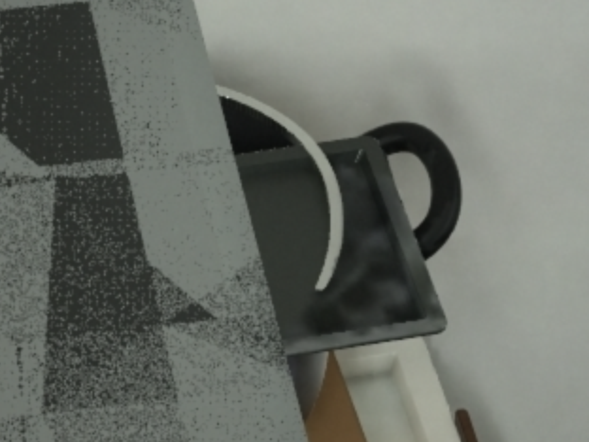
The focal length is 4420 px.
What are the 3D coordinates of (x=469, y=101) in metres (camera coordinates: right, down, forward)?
(0.103, -0.071, 2.613)

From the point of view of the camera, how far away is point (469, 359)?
9.126 feet

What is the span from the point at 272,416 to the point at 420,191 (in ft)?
5.027

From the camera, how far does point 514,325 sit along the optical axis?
2.767 m

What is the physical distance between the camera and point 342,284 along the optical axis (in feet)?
7.782

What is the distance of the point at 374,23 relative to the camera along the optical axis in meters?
2.551

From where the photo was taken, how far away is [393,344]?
270.4 centimetres

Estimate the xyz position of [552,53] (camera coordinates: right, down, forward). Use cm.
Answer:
(15.1, -9.8, 259.8)

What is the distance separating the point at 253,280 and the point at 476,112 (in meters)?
1.489

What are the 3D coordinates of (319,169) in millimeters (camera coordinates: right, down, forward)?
(14, -28, 2420)

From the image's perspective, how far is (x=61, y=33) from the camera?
117.8 cm

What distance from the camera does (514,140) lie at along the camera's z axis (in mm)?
2645

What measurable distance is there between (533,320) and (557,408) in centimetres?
9.1

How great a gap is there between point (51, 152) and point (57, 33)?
0.147 feet

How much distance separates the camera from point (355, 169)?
2431 mm

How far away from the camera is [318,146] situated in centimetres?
243.1
